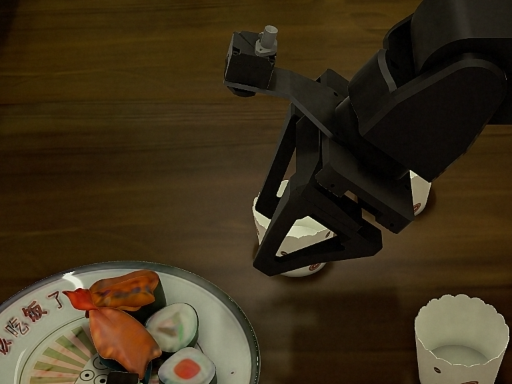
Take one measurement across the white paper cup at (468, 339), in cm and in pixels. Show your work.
True span ≈ 6.0 cm
Opposite edges: (415, 339), (509, 339)
Apparent span = 509 − 415 = 94 px
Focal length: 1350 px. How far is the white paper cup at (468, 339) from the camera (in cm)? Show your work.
Distance from the camera = focal length × true span ÷ apparent span = 1350 × 6.0 ÷ 94 = 86.2 cm
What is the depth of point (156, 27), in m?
1.198
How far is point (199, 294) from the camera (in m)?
0.911
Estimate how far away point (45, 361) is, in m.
0.880
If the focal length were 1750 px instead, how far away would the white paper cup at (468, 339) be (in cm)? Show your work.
Distance from the camera = focal length × true span ÷ apparent span = 1750 × 6.0 ÷ 94 = 111.7 cm
